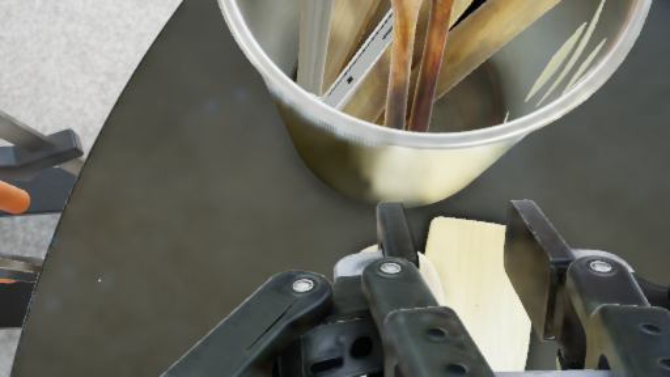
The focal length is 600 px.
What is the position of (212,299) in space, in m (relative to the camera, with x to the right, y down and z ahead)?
(-0.067, 0.061, 0.327)

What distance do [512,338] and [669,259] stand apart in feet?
0.33

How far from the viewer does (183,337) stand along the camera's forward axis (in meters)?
0.32

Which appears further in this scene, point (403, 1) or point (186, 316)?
point (186, 316)

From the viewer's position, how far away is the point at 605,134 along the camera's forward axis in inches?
13.49

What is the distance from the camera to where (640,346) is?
0.09 m

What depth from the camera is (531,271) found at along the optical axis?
0.14 meters

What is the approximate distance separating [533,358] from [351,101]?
0.17 m

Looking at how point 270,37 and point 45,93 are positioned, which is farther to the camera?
point 45,93

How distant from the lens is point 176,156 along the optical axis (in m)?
0.34

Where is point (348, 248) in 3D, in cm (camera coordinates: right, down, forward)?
(0.8, 3.3, 33.2)

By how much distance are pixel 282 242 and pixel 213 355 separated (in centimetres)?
23.6

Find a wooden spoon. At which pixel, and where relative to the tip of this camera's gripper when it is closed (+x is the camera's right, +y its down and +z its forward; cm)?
(439,22), offset (0.3, -7.2, 4.3)

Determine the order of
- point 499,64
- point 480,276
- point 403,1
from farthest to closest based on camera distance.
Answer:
point 499,64
point 480,276
point 403,1

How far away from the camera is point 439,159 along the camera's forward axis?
20.6 centimetres

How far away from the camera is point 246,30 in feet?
0.61

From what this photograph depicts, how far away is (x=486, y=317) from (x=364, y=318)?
21.4cm

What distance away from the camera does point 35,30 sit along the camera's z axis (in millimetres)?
1196
